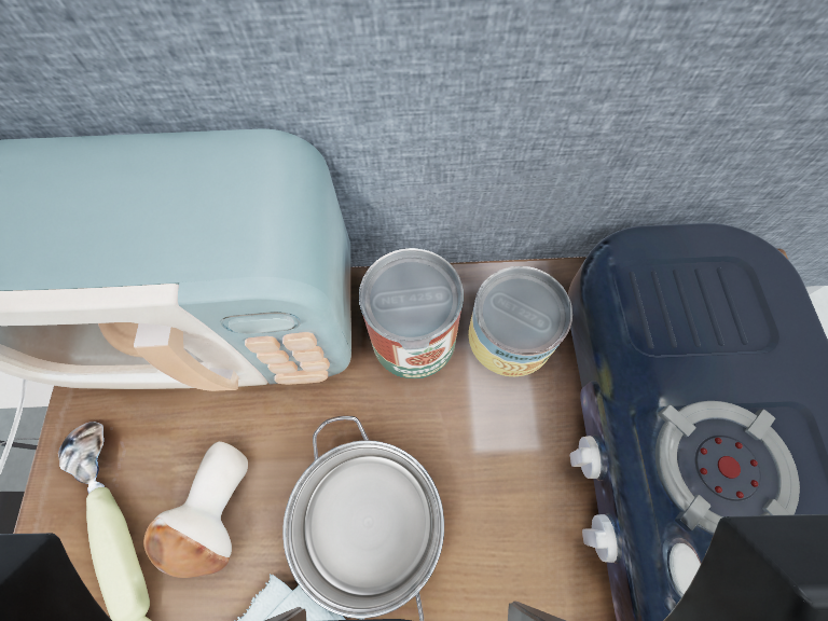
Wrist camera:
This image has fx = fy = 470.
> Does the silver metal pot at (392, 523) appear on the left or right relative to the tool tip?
left
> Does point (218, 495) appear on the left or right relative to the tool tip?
left
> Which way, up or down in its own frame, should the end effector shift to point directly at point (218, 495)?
down
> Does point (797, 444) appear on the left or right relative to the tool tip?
right
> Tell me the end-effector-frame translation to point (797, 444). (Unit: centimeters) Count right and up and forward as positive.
[24.4, -3.7, 14.7]
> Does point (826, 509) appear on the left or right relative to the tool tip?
right
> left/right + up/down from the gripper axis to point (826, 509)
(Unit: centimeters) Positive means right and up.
[24.8, -6.6]
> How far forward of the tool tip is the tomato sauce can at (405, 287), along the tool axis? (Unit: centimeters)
18.9
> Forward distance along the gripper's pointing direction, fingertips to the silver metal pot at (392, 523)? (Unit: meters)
0.155
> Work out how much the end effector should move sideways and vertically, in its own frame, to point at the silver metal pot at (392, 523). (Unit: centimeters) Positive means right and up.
[-1.0, -10.1]
